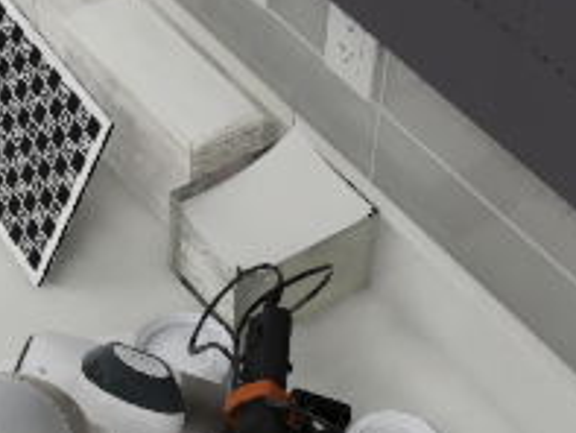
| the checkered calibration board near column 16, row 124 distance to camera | 5.6 feet. |
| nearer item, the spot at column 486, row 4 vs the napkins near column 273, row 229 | The spot at column 486, row 4. |
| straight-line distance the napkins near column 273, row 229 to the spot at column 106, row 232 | 0.7 feet. |
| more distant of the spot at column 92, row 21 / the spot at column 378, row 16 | The spot at column 92, row 21. |
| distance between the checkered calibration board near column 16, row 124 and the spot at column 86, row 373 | 1.6 feet. |
